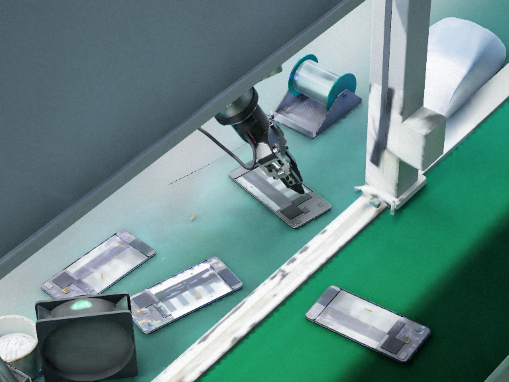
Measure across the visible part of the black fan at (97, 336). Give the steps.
Actual span: about 12.3 cm
Edges: (38, 343), (133, 332)
Span in pixels = sqrt((133 - 38)^2 + (343 - 332)^2) = 96 px
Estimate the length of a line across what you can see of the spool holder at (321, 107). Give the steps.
Actual span: about 11.4 cm
Edges: (301, 134), (334, 71)
Span in pixels = sqrt((334 - 301)^2 + (134 - 71)^2) = 71 px
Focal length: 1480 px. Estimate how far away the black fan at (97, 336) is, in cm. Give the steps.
Depth = focal length * actual span / span in pixels = 1480 * 12.3 / 96 = 189.6 cm
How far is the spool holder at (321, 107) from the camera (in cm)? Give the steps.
Depth = focal length * actual span / span in pixels = 1480 * 11.4 / 71 = 237.6 cm
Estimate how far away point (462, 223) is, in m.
2.177
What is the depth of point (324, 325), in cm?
202.2
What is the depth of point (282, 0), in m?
1.770
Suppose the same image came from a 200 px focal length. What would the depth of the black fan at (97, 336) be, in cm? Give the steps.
Depth = focal length * actual span / span in pixels = 200 * 12.3 / 96 = 25.6 cm
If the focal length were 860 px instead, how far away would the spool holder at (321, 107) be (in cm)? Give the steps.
Depth = focal length * actual span / span in pixels = 860 * 11.4 / 71 = 138.1 cm
